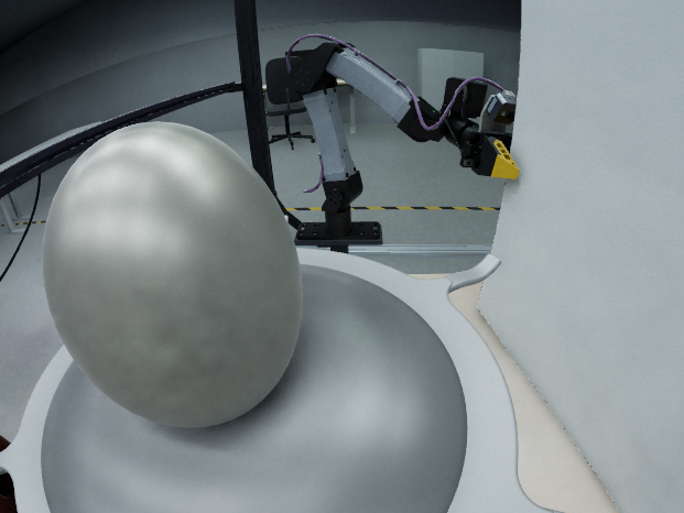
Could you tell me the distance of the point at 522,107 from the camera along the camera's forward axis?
0.38 meters

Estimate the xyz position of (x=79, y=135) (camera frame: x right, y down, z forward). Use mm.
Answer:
(-552, -248, 520)

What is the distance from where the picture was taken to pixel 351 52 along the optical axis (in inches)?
21.74

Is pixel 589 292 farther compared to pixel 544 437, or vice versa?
pixel 544 437

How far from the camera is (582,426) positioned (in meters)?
0.34

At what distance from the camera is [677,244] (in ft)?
0.66

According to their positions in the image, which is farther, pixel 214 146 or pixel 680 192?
pixel 680 192

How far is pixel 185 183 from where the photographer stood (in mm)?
23

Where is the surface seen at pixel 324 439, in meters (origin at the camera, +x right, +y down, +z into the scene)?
(-0.002, 0.020, 0.033)

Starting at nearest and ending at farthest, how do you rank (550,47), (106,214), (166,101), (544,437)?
(106,214) → (550,47) → (544,437) → (166,101)

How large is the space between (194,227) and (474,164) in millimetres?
527

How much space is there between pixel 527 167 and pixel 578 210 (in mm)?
105

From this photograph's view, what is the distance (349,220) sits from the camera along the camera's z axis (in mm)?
780

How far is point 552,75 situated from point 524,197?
0.18 m

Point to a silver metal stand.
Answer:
[210, 400]

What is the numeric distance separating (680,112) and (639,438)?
1.154ft

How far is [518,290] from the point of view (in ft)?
1.55

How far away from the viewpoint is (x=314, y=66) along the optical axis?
22.24 inches
